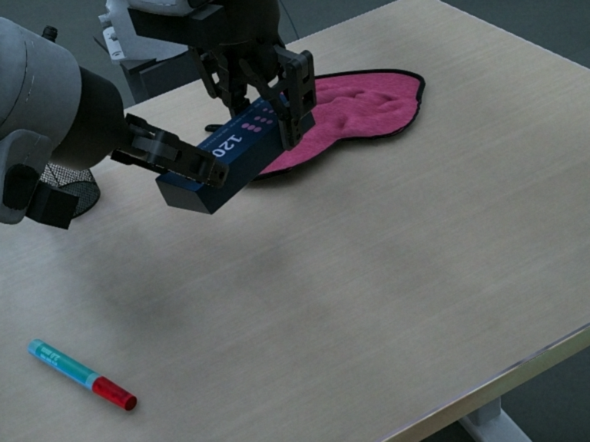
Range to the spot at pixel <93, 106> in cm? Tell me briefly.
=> Depth: 51.1 cm.
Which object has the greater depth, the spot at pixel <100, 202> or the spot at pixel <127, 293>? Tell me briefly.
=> That's the spot at pixel <100, 202>.
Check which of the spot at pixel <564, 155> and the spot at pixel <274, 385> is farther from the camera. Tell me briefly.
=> Looks like the spot at pixel <564, 155>.
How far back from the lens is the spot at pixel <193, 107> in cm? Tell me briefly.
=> Roughly 103.7 cm.
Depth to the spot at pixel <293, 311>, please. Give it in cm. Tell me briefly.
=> Looks like 68.2 cm.
